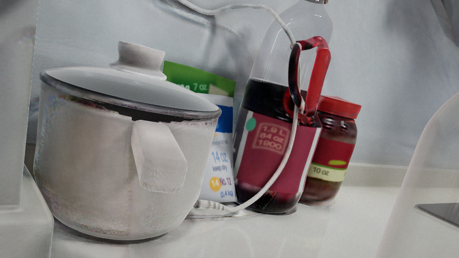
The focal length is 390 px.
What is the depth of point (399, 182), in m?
0.90
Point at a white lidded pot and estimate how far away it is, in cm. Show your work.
Location: (122, 168)
Edges: (34, 151), (201, 186)
Apparent size = √((201 - 34)² + (186 - 151)²) = 171 px
Real size ≈ 14.9 cm
Distance = focal length × real size / apparent size = 390 × 14.9 / 171 = 34.0 cm
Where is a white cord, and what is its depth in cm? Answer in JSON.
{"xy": [215, 205], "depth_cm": 44.3}
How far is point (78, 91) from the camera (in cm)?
29.6
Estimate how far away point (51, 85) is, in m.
0.31
